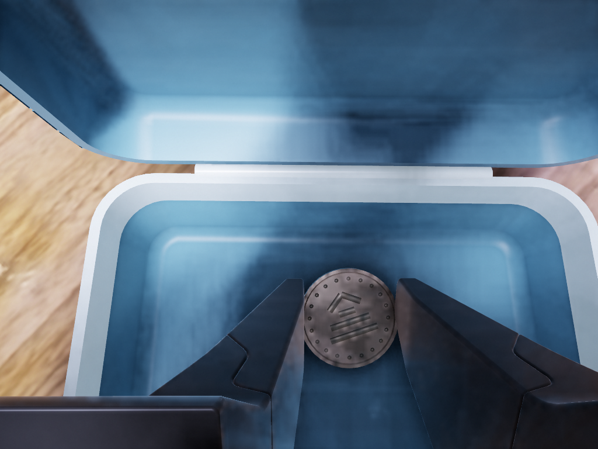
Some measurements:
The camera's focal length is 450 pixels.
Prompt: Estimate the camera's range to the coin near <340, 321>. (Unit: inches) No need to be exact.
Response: 4

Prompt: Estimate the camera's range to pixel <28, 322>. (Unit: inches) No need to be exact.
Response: 5

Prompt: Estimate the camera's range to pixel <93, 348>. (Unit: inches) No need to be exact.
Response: 4

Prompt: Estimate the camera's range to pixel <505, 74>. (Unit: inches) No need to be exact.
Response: 4

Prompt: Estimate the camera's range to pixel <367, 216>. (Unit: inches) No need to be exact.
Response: 5

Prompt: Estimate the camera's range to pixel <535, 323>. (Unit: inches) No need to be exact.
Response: 5

